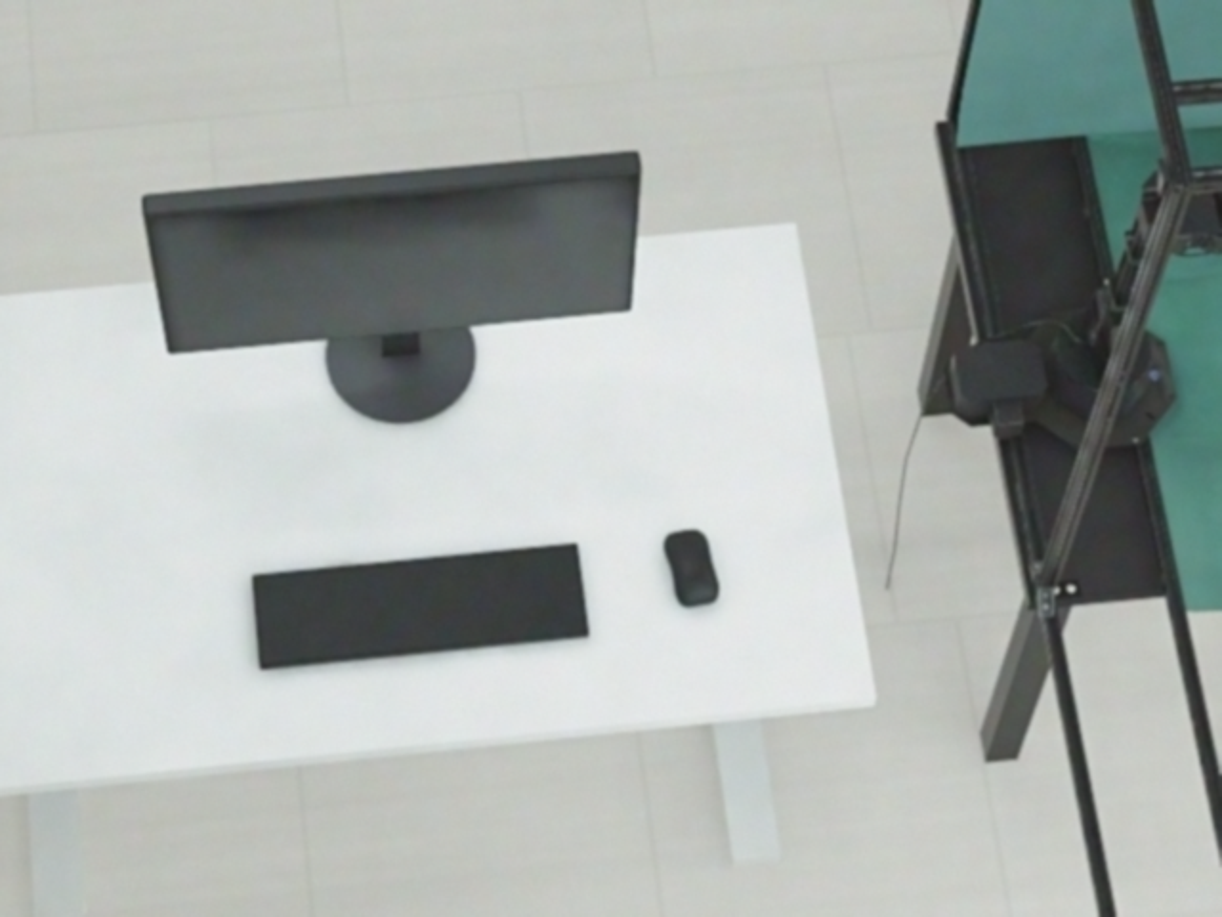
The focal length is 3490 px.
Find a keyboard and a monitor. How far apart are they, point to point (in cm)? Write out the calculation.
Keyboard: at (554, 589), depth ≈ 444.8 cm
Monitor: at (403, 300), depth ≈ 440.0 cm
Difference in the image plane ≈ 41.1 cm
Depth difference = 444.8 − 440.0 = 4.8 cm
Total distance = √(difference in the image plane² + depth difference²) = √(41.1² + 4.8²) = 41.4 cm
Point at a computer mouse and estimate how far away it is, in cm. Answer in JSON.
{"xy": [692, 554], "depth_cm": 445.5}
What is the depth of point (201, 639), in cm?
442.3
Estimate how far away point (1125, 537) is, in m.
4.50
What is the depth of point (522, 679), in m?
4.41
